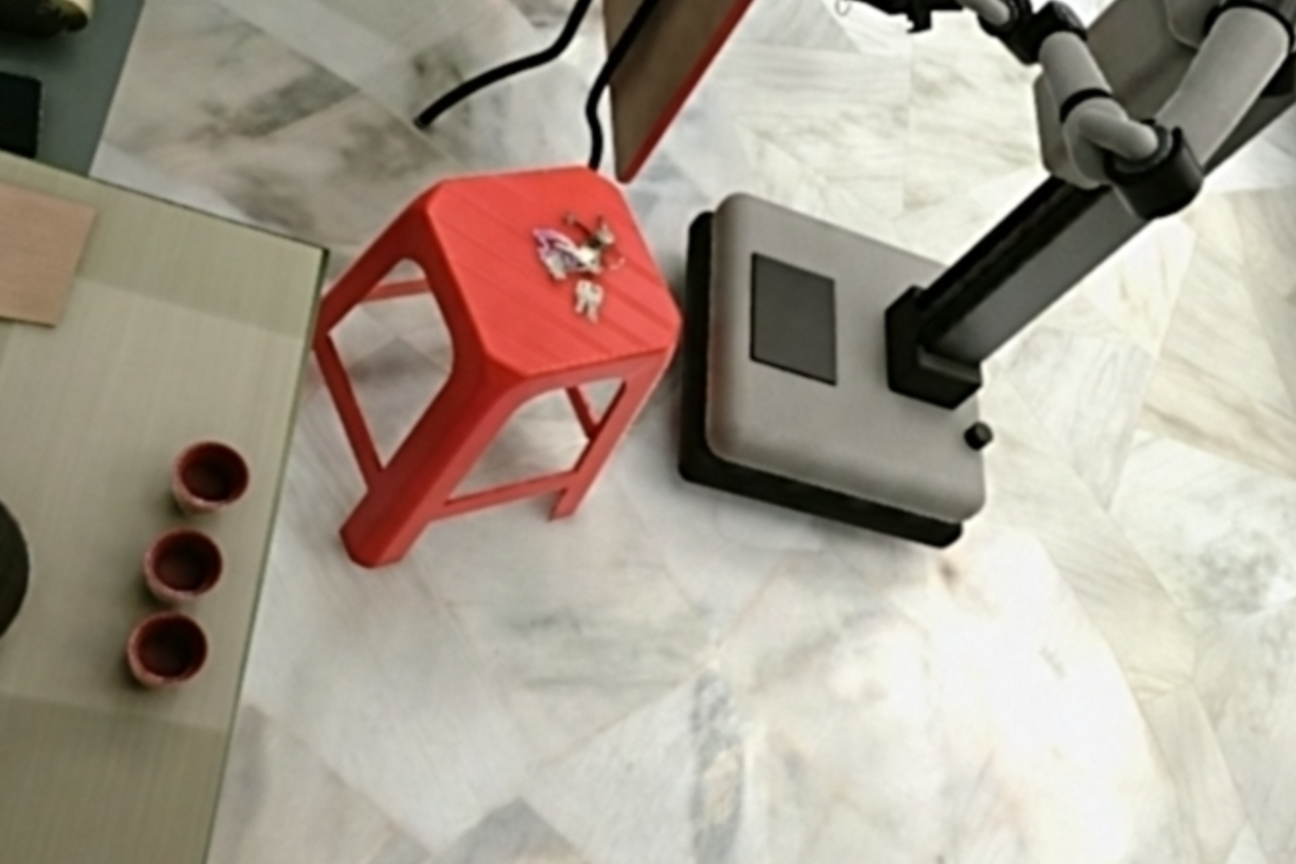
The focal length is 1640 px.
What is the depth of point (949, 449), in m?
2.528
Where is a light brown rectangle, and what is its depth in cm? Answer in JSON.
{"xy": [22, 273], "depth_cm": 112.4}
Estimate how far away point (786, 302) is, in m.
2.496
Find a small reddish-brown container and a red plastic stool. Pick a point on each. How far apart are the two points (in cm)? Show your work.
Small reddish-brown container: at (187, 565), depth ≈ 107.1 cm
Red plastic stool: at (497, 221), depth ≈ 197.8 cm
Difference across the image ≈ 26.4 cm
Depth difference = 197.8 - 107.1 = 90.7 cm
Total distance = √(difference across the image² + depth difference²) = √(26.4² + 90.7²) = 94.5 cm
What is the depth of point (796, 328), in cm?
247.9
